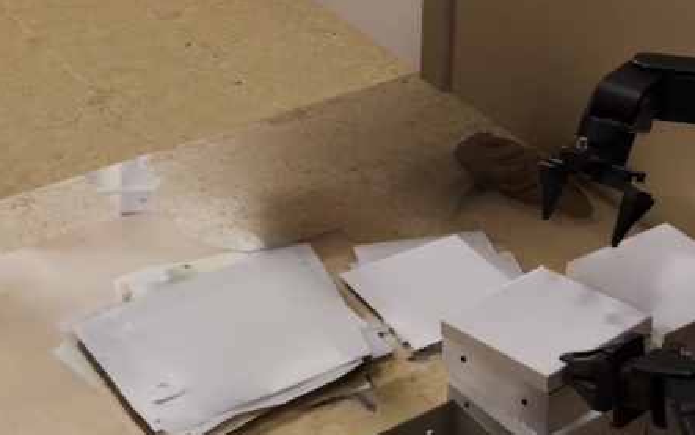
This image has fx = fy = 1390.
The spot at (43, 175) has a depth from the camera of two hundred seventy-six centimetres.
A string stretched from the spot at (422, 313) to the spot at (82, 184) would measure seventy-eight centimetres.
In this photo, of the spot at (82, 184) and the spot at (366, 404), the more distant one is the spot at (82, 184).
